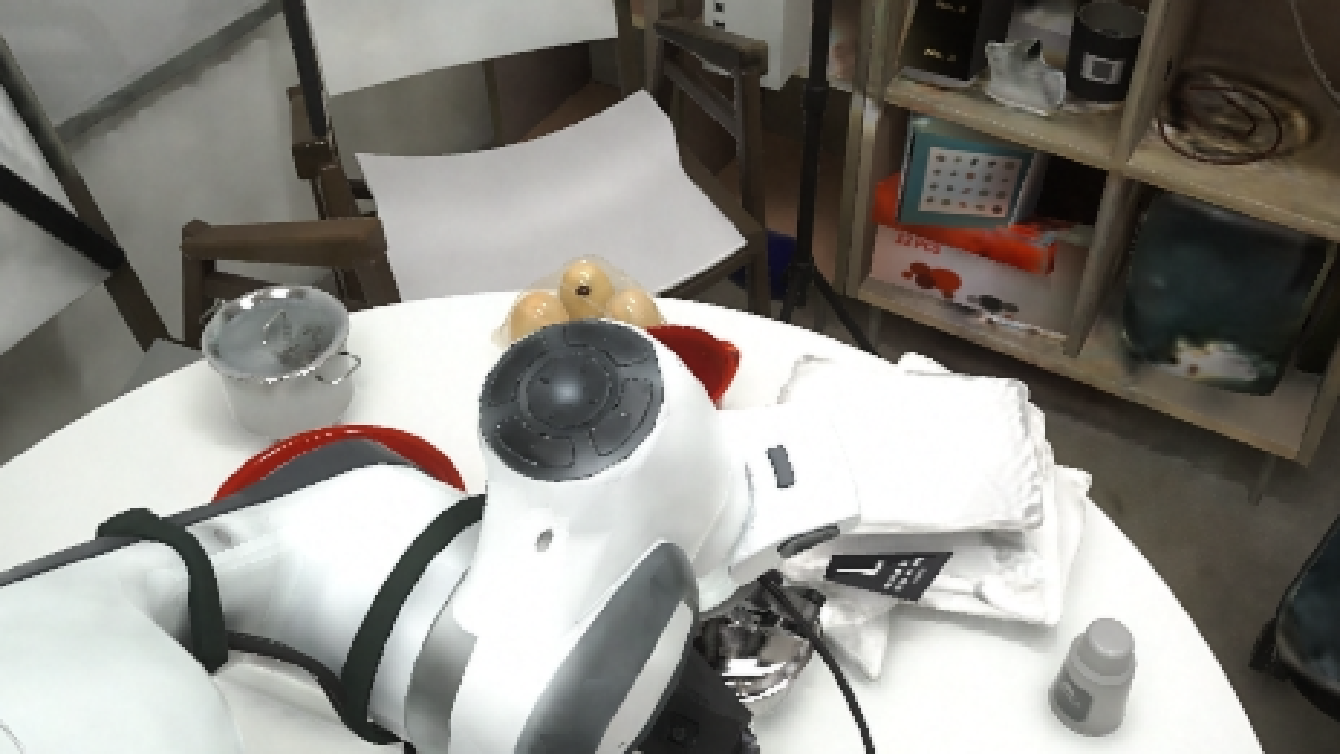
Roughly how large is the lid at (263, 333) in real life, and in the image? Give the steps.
True span ≈ 9.9 cm
Edge pixels: (202, 333), (346, 333)
Apparent span = 346 - 202 = 144 px
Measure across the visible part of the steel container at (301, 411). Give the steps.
True span ≈ 8.6 cm
Edge pixels: (231, 409), (355, 381)
Apparent span = sqrt((355 - 231)^2 + (409 - 381)^2) = 127 px
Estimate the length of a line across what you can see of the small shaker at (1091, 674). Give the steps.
True span ≈ 4.1 cm
Edge pixels: (1063, 660), (1129, 693)
Apparent span = sqrt((1129 - 1063)^2 + (693 - 660)^2) = 74 px
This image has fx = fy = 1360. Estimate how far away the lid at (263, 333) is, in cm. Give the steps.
Distance = focal length * true span / apparent span = 1360 * 9.9 / 144 = 93.5 cm
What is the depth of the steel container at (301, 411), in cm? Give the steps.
Distance = focal length * true span / apparent span = 1360 * 8.6 / 127 = 92.1 cm
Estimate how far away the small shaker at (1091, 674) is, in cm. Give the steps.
Distance = focal length * true span / apparent span = 1360 * 4.1 / 74 = 75.4 cm
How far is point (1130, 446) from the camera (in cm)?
198.5
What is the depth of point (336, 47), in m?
1.735
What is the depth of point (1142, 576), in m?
0.912
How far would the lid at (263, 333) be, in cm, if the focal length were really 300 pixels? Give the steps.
Distance = focal length * true span / apparent span = 300 * 9.9 / 144 = 20.6 cm
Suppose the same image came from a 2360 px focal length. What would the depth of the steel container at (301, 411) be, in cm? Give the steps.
Distance = focal length * true span / apparent span = 2360 * 8.6 / 127 = 159.8 cm
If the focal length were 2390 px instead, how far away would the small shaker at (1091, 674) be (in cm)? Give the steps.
Distance = focal length * true span / apparent span = 2390 * 4.1 / 74 = 132.4 cm
